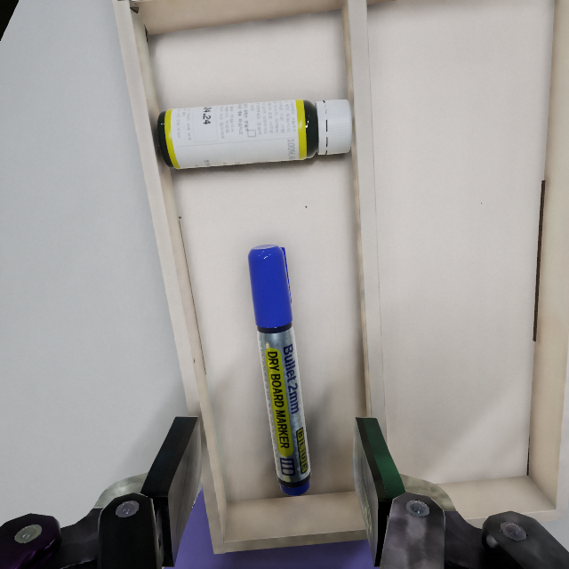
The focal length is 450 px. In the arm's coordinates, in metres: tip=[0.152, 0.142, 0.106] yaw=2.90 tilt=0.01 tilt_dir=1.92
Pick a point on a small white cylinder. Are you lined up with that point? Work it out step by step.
Small white cylinder: at (207, 132)
Going straight down, the gripper lands at: (278, 357)
Error right in the image ≈ -0.028 m
Error up in the image ≈ 0.100 m
Image right, in the arm's axes = (cos(yaw), sin(yaw)) = (cos(2.90), sin(2.90)) = (-0.971, 0.239)
Image up, in the arm's axes = (-sin(yaw), cos(yaw)) = (-0.239, -0.971)
Move = error right × image right + error up × image up = -0.028 × (-0.971, 0.239) + 0.100 × (-0.239, -0.971) = (0.003, -0.104) m
Goal = tip + move = (0.152, 0.142) + (0.003, -0.104) = (0.155, 0.038) m
Length of the move = √(0.003² + (-0.104)²) = 0.104 m
Lined up (within 0.02 m)? 0.104 ≥ 0.02, so no
